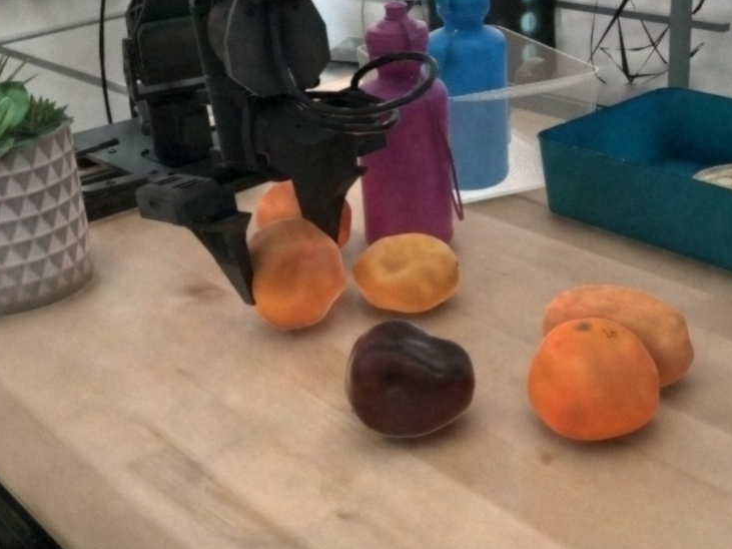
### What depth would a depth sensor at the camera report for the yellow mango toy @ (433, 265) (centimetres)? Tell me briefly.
It's about 79.0 centimeters away.

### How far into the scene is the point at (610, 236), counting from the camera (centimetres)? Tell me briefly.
91.2 centimeters.

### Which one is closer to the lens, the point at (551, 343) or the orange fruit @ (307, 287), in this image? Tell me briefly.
the point at (551, 343)

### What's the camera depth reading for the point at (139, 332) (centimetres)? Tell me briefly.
About 81.9 centimeters.

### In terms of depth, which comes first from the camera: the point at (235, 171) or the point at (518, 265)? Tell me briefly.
Should be the point at (235, 171).

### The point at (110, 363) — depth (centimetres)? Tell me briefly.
Estimated at 78.0 centimeters.

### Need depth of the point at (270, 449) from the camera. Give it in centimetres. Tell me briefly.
Roughly 67.0 centimeters from the viewpoint.

